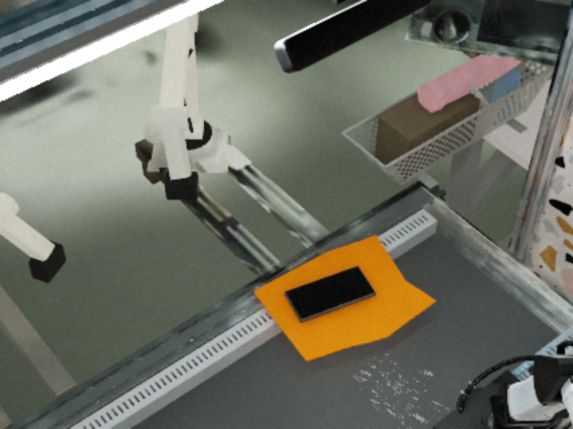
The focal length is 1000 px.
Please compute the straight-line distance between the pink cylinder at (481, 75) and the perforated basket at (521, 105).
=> 0.7 feet
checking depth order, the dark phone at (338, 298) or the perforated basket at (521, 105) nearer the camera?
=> the dark phone
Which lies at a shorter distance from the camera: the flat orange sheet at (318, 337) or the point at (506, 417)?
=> the point at (506, 417)
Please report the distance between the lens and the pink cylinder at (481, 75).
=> 6.8 feet
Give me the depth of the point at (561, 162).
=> 5.7 feet
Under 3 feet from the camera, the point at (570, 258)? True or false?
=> false
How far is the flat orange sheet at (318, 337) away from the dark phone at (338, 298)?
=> 0.3 feet
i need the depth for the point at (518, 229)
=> 6.2 feet
